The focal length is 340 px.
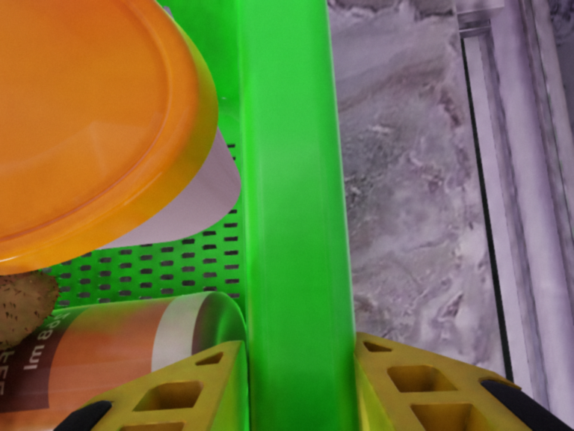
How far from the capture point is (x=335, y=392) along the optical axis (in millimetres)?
73

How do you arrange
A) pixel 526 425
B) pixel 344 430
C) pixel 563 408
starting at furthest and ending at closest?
1. pixel 563 408
2. pixel 344 430
3. pixel 526 425

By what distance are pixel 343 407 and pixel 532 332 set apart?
216 mm

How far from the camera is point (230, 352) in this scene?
8.0cm

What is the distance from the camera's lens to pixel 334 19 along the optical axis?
207 millimetres

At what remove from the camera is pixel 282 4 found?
0.088m

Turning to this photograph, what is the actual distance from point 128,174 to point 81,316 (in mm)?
90

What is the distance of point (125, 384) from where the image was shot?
0.067 m

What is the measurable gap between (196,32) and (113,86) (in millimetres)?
84

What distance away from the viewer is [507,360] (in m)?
0.219

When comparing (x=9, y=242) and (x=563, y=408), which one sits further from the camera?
(x=563, y=408)

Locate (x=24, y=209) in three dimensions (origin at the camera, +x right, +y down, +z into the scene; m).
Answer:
(-0.064, -0.001, 0.081)

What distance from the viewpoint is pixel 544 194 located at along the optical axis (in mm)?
224

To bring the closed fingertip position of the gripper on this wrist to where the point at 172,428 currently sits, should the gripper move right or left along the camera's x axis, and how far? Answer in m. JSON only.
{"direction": "left", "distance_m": 0.020}

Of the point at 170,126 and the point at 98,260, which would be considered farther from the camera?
the point at 98,260

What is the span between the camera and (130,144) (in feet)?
0.264

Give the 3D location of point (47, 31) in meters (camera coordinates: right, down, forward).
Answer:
(-0.062, -0.047, 0.087)

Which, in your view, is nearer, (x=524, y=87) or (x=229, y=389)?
(x=229, y=389)

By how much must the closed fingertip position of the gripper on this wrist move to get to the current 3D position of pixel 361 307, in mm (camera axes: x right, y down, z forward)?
(40, 13, 94)

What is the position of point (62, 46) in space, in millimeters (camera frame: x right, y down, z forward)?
(-57, -43, 85)

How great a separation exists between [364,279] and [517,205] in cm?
12.6

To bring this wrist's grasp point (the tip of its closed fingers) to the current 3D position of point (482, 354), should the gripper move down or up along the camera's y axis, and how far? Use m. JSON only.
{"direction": "down", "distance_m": 0.034}

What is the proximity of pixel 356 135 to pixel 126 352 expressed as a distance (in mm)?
157

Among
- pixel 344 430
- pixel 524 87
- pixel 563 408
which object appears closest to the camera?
pixel 344 430

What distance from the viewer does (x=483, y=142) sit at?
233mm

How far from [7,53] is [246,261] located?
0.267 feet

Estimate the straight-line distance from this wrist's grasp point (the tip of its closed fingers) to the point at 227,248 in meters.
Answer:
0.096
